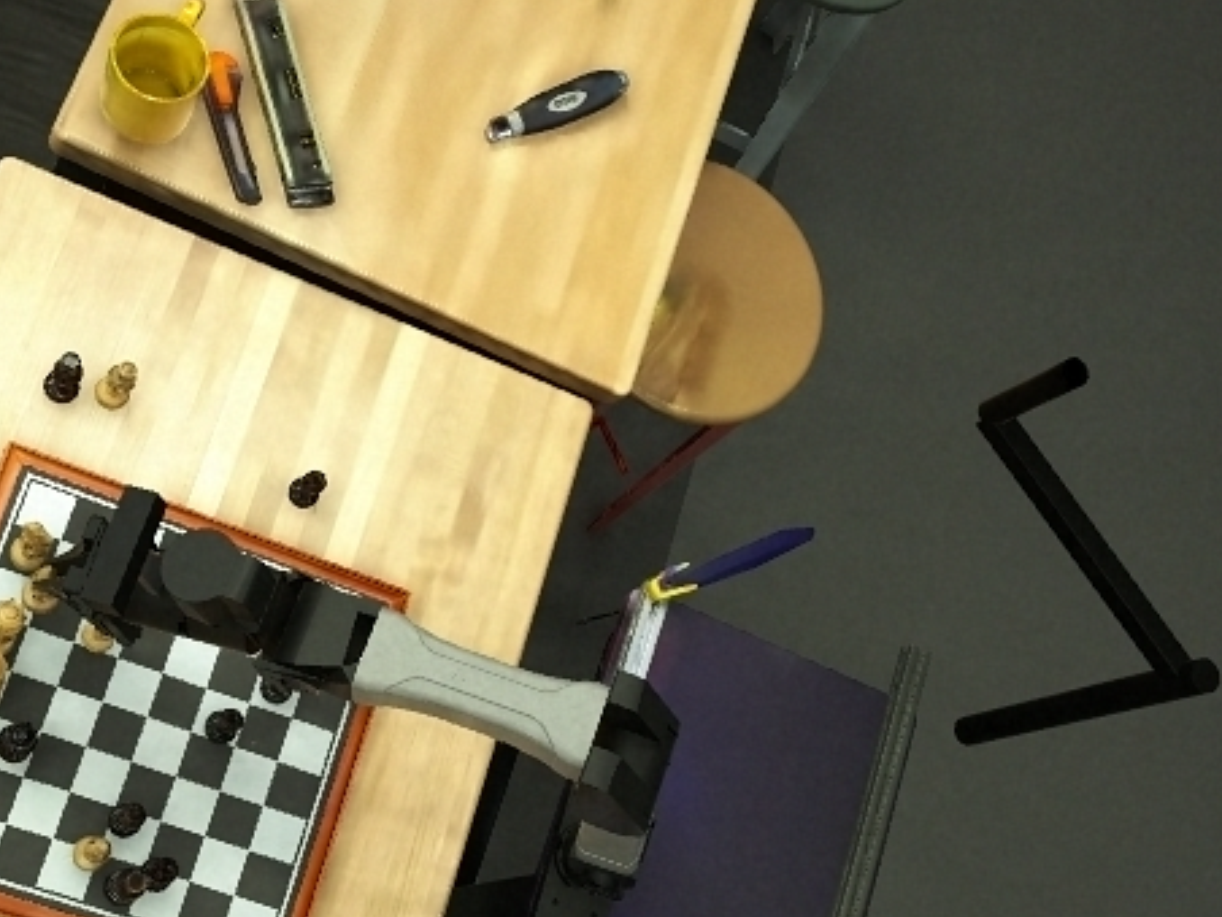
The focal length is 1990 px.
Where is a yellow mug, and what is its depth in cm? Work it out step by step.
Position in the image: (155, 82)
Endpoints: (155, 13), (155, 142)
Apparent size = 142 - 13 = 129 px
Actual size ≈ 11.6 cm
Distance = focal length × actual size / apparent size = 1990 × 11.6 / 129 = 178.9 cm
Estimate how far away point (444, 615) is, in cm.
181.9
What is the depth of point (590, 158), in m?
1.995
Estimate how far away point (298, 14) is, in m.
1.913
